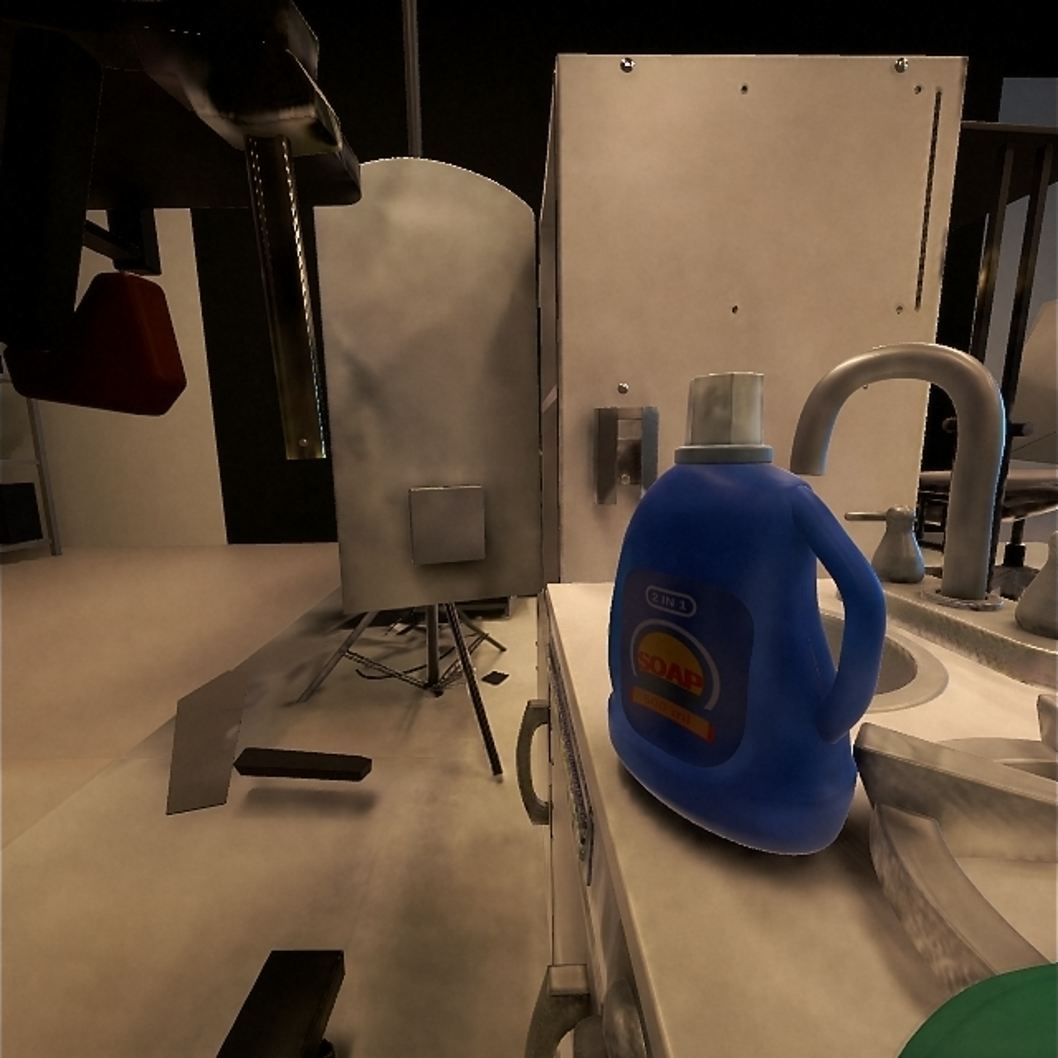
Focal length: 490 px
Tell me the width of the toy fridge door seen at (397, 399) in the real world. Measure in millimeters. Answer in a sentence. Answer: I'd put it at 248 millimetres.
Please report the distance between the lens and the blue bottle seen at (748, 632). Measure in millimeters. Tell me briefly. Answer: 121 millimetres or so.
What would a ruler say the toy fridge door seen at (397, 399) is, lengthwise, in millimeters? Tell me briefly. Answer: 512 millimetres, roughly.
